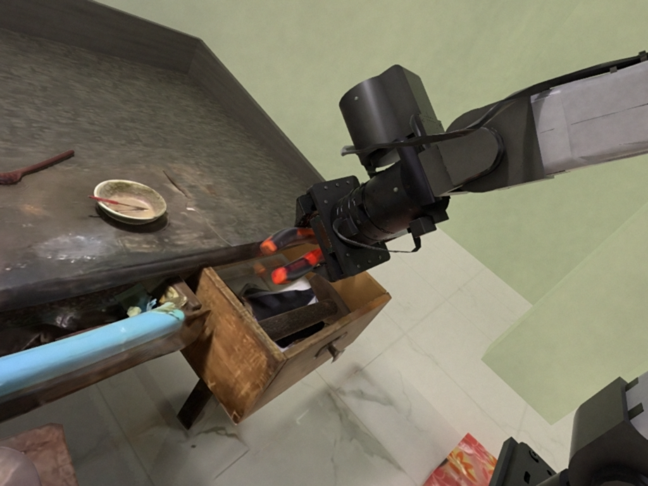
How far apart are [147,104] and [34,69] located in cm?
15.3

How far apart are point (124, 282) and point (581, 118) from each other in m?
0.39

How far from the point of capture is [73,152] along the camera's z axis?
44.0 cm

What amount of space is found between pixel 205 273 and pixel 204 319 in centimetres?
5.2

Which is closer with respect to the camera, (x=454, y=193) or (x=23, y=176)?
(x=454, y=193)

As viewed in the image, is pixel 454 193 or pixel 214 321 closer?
pixel 454 193

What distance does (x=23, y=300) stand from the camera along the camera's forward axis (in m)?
0.30

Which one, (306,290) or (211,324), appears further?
(306,290)

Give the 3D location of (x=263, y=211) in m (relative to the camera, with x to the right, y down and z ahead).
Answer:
(-0.089, -0.046, 0.562)

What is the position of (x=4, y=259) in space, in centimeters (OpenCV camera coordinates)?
(-25.2, 1.3, 30.1)

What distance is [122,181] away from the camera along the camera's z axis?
0.42 m

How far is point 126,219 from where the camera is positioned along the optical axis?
0.38 meters

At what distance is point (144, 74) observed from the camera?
2.448 feet

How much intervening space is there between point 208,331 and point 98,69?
523 millimetres

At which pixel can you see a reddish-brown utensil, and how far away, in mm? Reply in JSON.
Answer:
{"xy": [8, 175], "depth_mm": 360}

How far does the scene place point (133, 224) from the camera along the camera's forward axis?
1.322 feet

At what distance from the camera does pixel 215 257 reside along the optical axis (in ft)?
1.48

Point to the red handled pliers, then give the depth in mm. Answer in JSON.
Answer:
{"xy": [275, 243], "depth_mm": 417}

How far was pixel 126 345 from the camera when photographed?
33.3 centimetres
